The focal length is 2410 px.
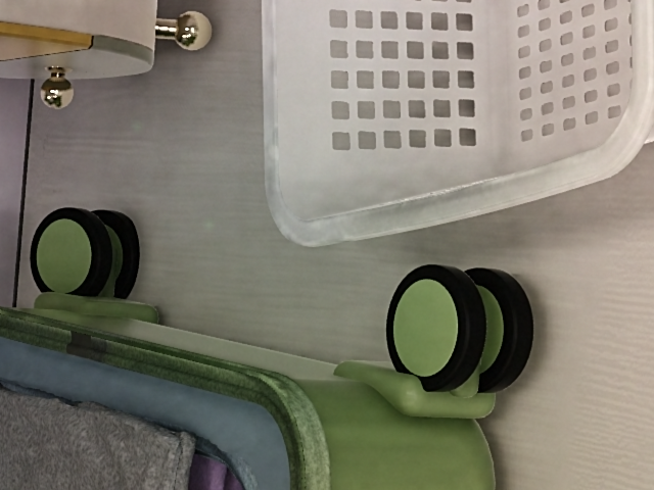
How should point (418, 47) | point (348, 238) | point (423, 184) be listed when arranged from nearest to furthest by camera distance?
point (348, 238)
point (423, 184)
point (418, 47)

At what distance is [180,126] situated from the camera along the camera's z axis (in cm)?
138.2

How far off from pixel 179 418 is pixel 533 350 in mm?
174

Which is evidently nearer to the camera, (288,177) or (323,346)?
(288,177)

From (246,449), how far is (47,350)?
7.96 inches

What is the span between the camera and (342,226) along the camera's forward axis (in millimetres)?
1036

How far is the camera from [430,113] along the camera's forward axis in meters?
1.11

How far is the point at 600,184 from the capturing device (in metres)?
1.07

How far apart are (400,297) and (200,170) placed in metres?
0.30

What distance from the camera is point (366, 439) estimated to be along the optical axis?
1.06 metres

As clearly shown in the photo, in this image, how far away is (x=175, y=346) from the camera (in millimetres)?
1191

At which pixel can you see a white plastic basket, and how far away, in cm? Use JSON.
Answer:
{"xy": [295, 116], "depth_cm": 109.1}

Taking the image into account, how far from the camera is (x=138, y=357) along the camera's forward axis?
116.3 cm

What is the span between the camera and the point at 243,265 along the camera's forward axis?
1.31 metres

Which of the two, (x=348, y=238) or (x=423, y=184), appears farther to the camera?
(x=423, y=184)

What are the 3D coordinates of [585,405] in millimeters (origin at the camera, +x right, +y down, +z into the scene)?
(114, 71, 1066)

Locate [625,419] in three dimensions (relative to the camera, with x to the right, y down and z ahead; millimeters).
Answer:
(129, 75, 1042)

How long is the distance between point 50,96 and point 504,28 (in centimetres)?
34.6
